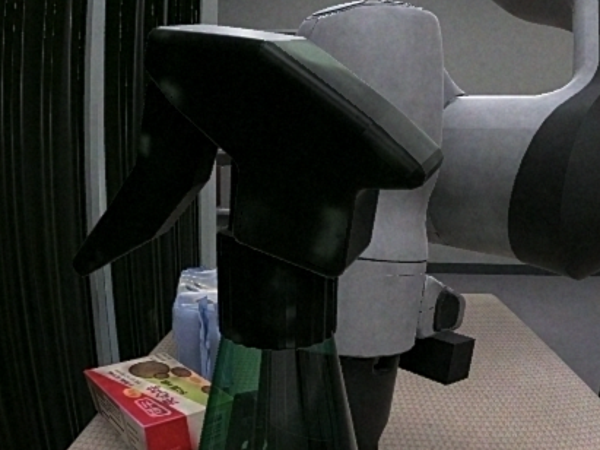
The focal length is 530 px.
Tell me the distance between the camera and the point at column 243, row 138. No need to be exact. 10 cm
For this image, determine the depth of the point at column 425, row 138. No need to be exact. 10 cm
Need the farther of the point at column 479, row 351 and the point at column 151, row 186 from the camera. the point at column 479, row 351
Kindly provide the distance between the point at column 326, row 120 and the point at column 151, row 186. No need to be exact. 5 cm
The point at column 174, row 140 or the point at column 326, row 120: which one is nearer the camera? the point at column 326, row 120
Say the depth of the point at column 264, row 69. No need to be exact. 9 cm
